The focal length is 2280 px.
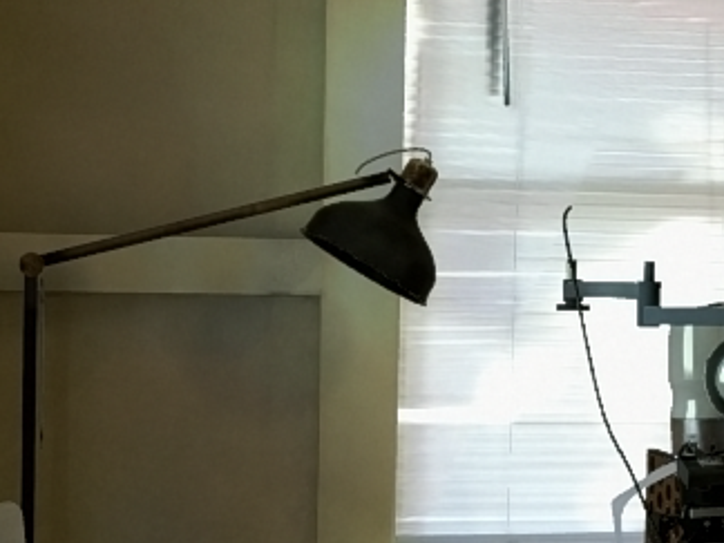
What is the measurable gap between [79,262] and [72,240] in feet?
0.113

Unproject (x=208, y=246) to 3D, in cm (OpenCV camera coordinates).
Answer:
(-22.8, -3.6, 342.0)

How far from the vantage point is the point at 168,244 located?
3.412m

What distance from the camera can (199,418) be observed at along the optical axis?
11.283 ft

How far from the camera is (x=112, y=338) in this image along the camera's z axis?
341.8cm

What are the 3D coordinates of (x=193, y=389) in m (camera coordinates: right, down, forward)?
(-0.253, 0.178, 3.437)

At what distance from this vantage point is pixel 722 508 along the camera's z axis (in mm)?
2673

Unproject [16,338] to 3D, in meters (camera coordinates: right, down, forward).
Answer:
(-0.510, 0.100, 3.398)

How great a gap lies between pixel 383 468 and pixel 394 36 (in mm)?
653

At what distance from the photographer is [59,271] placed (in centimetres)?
338.9

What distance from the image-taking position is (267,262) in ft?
11.264

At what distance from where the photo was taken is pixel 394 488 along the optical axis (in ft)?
11.368

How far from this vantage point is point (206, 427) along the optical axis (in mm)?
3441

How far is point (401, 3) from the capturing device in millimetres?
3450

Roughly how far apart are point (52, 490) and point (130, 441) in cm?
13.6
